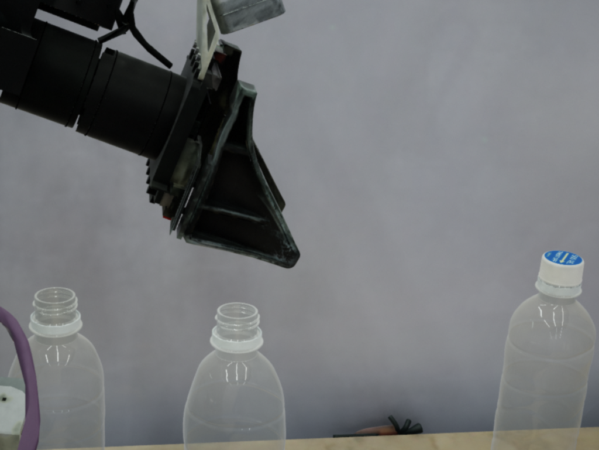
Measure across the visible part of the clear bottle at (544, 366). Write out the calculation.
Actual size ≈ 6.1 cm
Edges: (503, 360), (588, 373)
Apparent size = √((588 - 503)² + (373 - 360)²) = 86 px
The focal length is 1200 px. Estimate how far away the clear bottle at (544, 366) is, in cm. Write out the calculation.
Distance = focal length × actual size / apparent size = 1200 × 6.1 / 86 = 85.1 cm
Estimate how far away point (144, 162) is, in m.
0.929
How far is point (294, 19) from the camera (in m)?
0.910
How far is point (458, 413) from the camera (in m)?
1.059
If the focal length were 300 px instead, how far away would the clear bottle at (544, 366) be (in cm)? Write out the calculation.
Distance = focal length × actual size / apparent size = 300 × 6.1 / 86 = 21.3 cm
